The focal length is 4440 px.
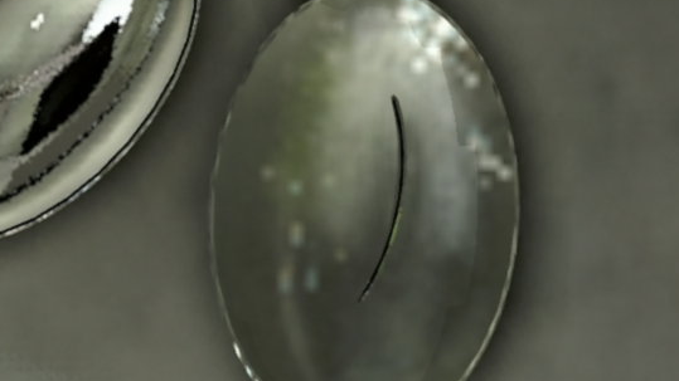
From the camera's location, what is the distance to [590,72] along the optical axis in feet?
1.67

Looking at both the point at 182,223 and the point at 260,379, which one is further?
the point at 182,223

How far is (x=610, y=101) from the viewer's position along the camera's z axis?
0.51m

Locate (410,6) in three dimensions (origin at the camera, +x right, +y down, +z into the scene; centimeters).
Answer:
(0.8, -2.1, 50.1)

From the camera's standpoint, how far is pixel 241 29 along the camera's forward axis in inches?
20.59

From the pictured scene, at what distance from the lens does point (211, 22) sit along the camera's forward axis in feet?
1.72

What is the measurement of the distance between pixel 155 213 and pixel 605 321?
0.186 ft

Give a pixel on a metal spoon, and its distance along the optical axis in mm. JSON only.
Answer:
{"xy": [394, 177], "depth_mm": 504}

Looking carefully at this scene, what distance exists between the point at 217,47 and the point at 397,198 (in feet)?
0.12

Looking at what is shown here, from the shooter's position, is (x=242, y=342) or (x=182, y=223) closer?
(x=242, y=342)

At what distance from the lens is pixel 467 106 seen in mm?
502

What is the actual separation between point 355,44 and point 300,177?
1.6cm

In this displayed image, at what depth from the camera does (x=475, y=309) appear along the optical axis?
1.626ft

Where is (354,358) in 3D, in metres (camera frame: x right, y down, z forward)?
(0.002, 0.019, 0.497)

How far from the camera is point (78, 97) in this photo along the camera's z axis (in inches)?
20.61

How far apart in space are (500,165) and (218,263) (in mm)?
35

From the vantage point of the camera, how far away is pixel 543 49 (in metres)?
0.51
